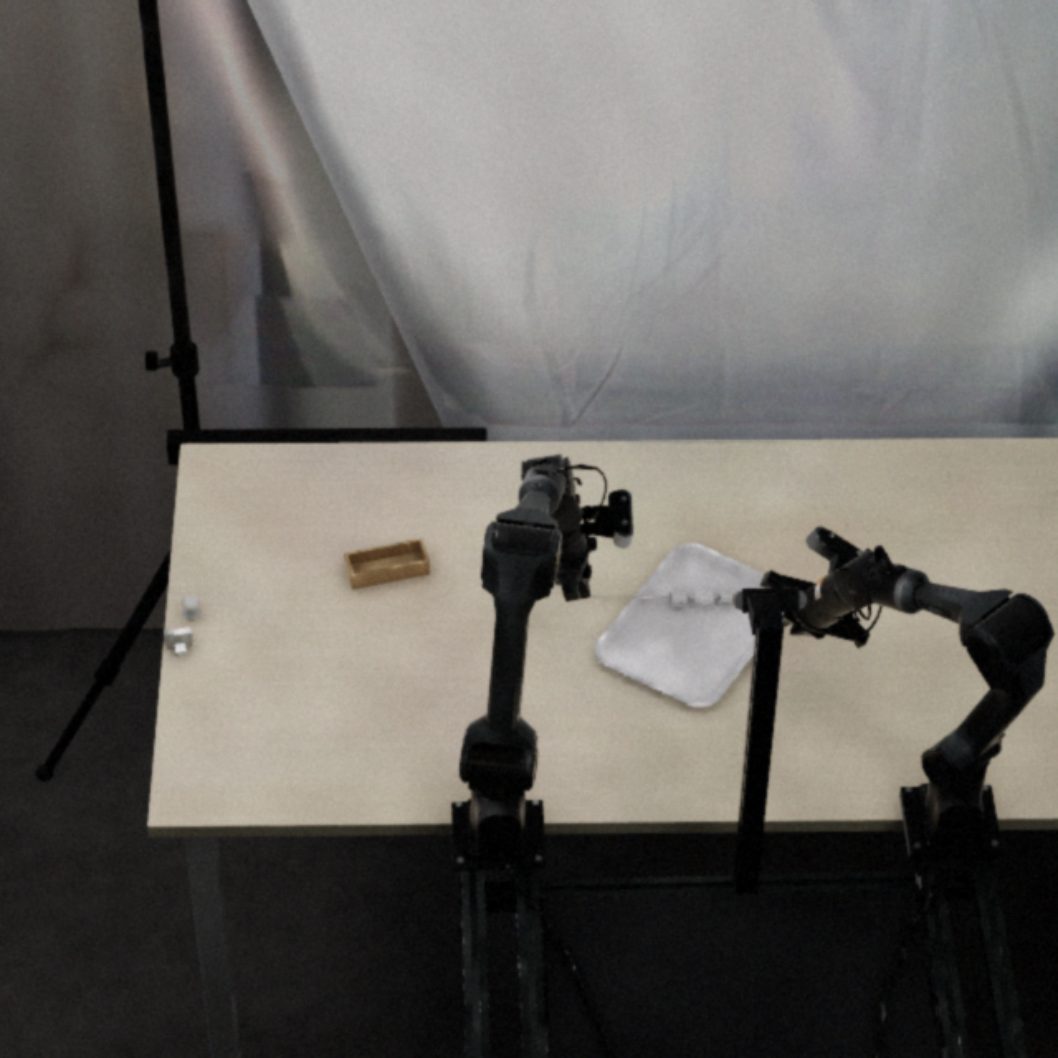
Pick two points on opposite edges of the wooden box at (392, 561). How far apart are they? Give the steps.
Physical span ≈ 12.1 cm
Opposite edges: (347, 571), (427, 555)
Span in the image = √((427 - 347)² + (571 - 555)²) = 82 px
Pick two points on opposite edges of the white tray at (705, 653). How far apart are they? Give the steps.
Physical span ≈ 20.0 cm
Opposite edges: (620, 612), (742, 670)
Span in the image = √((742 - 620)² + (670 - 612)²) = 135 px
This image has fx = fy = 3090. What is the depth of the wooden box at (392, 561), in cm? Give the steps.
Depth = focal length × physical span / span in the image = 3090 × 12.1 / 82 = 456.0 cm
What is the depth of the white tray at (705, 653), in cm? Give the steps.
Depth = focal length × physical span / span in the image = 3090 × 20.0 / 135 = 457.8 cm
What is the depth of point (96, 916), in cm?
498.3
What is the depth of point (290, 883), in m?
5.031
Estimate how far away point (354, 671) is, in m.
4.369
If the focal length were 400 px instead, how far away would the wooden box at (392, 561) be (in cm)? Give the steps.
Depth = focal length × physical span / span in the image = 400 × 12.1 / 82 = 59.0 cm
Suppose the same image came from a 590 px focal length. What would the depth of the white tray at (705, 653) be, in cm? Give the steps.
Depth = focal length × physical span / span in the image = 590 × 20.0 / 135 = 87.4 cm
